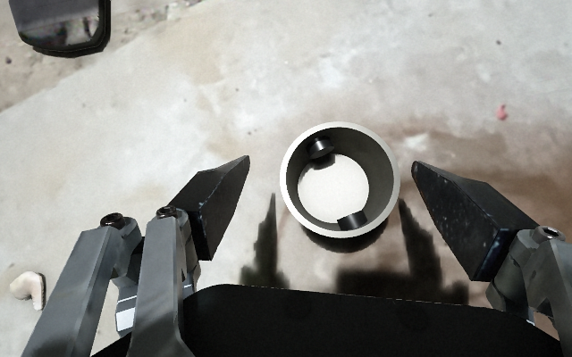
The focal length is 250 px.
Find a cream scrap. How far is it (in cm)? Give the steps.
Pixel: (31, 285)
Opposite edges: (16, 279), (43, 296)
Apparent size = √((43 − 16)² + (296 − 279)²) = 32 px
Real size ≈ 2.2 cm
Depth = focal length × real size / apparent size = 250 × 2.2 / 32 = 17.2 cm
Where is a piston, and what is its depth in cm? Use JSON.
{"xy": [346, 186], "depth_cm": 16.5}
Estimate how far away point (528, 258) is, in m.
0.06
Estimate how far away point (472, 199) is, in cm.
7.8
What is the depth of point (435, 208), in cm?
9.9
